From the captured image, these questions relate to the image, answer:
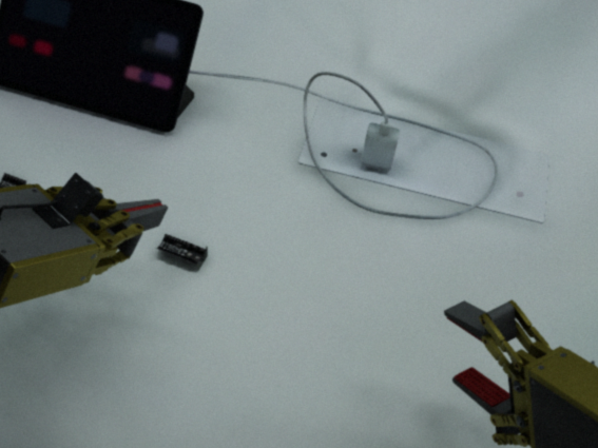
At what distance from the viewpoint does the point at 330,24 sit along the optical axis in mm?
1204

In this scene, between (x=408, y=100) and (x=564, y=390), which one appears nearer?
(x=564, y=390)

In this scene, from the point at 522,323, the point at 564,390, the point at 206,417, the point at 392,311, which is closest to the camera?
the point at 564,390

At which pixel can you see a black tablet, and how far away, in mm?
(96, 30), 1046 mm

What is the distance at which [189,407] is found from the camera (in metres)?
0.858

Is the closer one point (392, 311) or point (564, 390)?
point (564, 390)

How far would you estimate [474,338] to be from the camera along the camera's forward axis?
924 millimetres

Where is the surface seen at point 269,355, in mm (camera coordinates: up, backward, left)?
(-125, -896, 27)

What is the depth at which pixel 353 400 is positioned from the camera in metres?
0.874

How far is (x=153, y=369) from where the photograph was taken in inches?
34.59

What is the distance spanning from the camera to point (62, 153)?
103.0cm

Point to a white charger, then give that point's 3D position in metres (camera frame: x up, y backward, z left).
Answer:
(380, 157), at (0.076, -1.032, -0.092)

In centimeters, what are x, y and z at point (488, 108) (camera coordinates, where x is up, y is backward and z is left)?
(14.6, -113.2, -23.9)

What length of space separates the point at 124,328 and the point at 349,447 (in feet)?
0.794

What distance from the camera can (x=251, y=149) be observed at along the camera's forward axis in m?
1.056

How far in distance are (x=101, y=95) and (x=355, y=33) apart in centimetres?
34.6

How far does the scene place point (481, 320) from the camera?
0.743 meters

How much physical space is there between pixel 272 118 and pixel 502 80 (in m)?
0.311

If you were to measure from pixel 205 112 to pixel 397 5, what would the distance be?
13.22 inches
